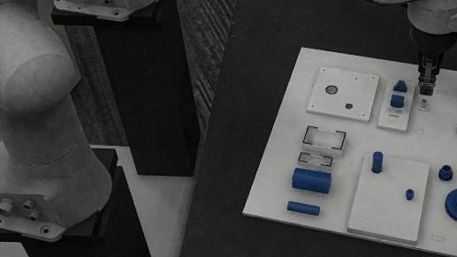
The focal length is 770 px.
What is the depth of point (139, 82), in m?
1.67
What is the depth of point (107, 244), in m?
1.22
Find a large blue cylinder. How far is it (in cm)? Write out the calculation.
Location: (307, 182)
Endpoints: (291, 177), (330, 183)
Apparent size = sqrt((330 - 291)^2 + (183 - 177)^2) = 39 px
Physical size: about 6.2 cm
Depth = focal length * physical size / apparent size = 770 * 6.2 / 39 = 122.4 cm
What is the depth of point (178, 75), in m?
1.72
